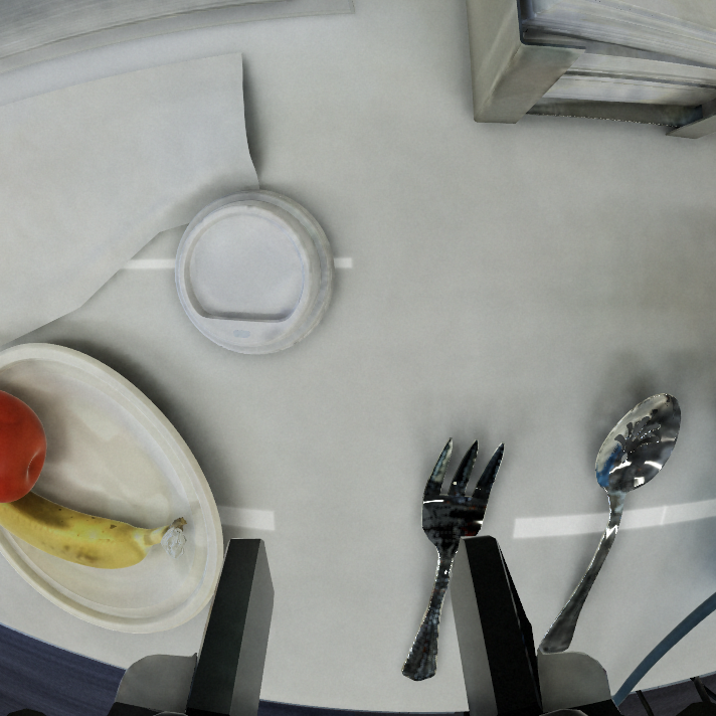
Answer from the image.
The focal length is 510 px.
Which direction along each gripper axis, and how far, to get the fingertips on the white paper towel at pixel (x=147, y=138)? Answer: left 12.8 centimeters / up 6.7 centimeters / forward 22.3 centimeters
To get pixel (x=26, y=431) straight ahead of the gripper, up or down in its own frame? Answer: down
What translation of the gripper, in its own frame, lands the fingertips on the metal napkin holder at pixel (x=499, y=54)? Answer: right 5.4 centimeters / up 10.4 centimeters / forward 14.2 centimeters
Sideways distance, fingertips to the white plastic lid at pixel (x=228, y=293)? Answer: left 7.2 centimeters
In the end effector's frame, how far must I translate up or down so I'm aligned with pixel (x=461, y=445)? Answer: down 10.0 centimeters
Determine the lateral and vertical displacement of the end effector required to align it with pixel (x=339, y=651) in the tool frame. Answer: left 1.7 centimeters / down 26.6 centimeters
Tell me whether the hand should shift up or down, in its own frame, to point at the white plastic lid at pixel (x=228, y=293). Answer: down
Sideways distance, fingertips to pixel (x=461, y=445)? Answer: right 5.6 centimeters
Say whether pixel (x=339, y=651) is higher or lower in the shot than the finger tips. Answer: lower
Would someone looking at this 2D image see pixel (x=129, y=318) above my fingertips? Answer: yes
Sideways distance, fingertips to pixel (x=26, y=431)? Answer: left 21.2 centimeters
